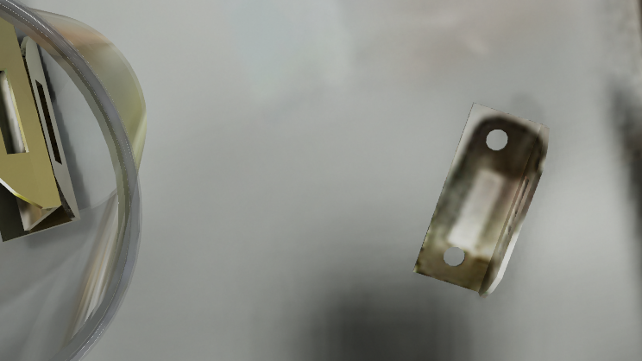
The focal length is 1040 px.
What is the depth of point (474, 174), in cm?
22.4
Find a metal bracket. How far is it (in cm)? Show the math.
Position in the image: (496, 208)
Edges: (455, 284), (515, 115)
Apparent size = sqrt((515 - 455)**2 + (284 - 115)**2) = 179 px
True size ~ 4.0 cm
Depth = focal length * true size / apparent size = 1040 * 4.0 / 179 = 23.2 cm
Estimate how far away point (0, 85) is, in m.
0.21
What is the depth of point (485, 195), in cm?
22.5
